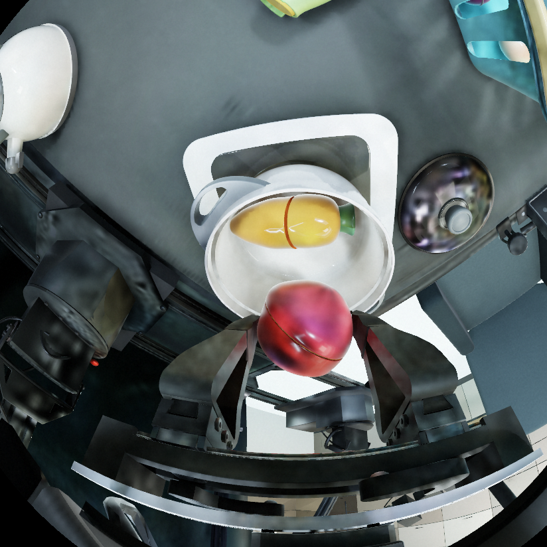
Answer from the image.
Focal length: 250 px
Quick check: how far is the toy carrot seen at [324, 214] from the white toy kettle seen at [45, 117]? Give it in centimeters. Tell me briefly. Somewhere around 26.3 cm.
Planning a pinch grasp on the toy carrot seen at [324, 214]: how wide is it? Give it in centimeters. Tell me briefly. The toy carrot seen at [324, 214]: about 4.3 cm.
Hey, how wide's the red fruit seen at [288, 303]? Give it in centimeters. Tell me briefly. Probably around 5.0 cm.
